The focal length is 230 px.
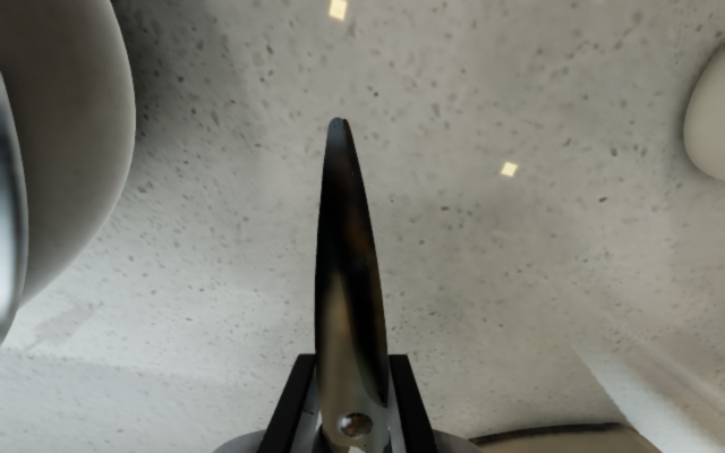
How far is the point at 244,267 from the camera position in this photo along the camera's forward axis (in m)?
0.13

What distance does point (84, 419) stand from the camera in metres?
0.17

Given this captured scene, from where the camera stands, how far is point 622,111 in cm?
10.5

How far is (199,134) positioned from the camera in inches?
4.13

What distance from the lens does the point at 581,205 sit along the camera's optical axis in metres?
0.12

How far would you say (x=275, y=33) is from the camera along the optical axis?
92 millimetres

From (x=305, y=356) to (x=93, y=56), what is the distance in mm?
97

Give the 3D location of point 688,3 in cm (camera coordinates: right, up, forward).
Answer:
(12.9, 8.8, 9.1)

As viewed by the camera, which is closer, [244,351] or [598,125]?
[598,125]

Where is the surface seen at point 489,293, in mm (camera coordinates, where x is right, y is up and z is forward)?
(78, -41, 141)

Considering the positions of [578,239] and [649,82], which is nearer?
[649,82]

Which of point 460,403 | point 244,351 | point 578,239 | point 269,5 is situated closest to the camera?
point 269,5

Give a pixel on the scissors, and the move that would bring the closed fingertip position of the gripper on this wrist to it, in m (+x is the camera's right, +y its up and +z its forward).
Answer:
[352, 387], offset (0.000, 0.003, -0.008)

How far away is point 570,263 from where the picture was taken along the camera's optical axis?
0.439 ft

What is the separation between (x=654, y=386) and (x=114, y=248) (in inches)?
14.75

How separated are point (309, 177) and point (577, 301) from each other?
0.583 feet

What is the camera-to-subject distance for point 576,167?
0.11 meters
